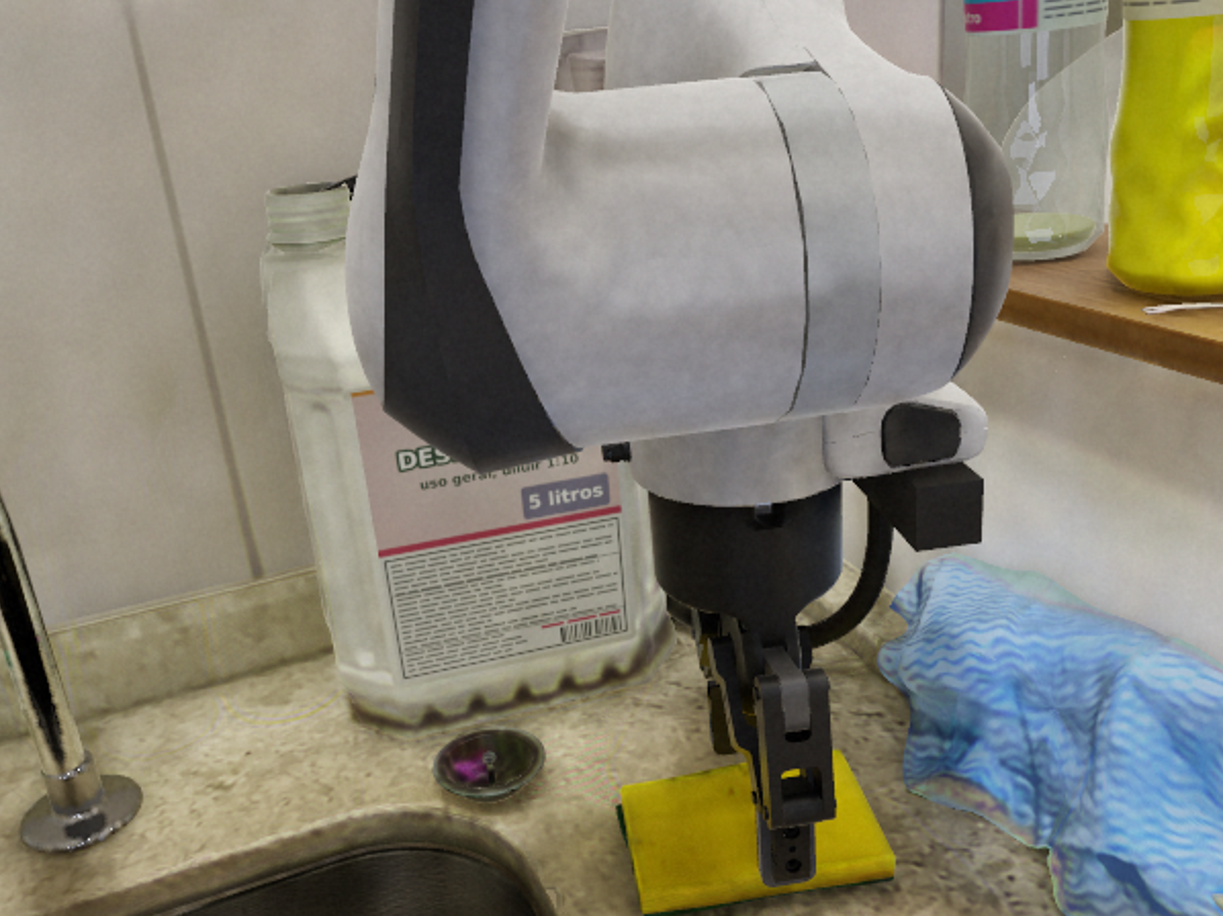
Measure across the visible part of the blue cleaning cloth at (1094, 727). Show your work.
Real size ≈ 10.9 cm
Edge pixels: (1034, 848), (1145, 627)
Size in pixels = √((1145 - 1034)² + (848 - 627)²) = 247 px
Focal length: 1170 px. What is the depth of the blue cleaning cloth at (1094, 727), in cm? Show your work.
Depth = focal length · real size / size in pixels = 1170 · 10.9 / 247 = 51.6 cm
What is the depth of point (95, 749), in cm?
64.2
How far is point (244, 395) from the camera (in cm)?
66.2
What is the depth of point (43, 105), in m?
0.577
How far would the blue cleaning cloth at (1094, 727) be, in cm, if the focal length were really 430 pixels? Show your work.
Depth = focal length · real size / size in pixels = 430 · 10.9 / 247 = 19.0 cm
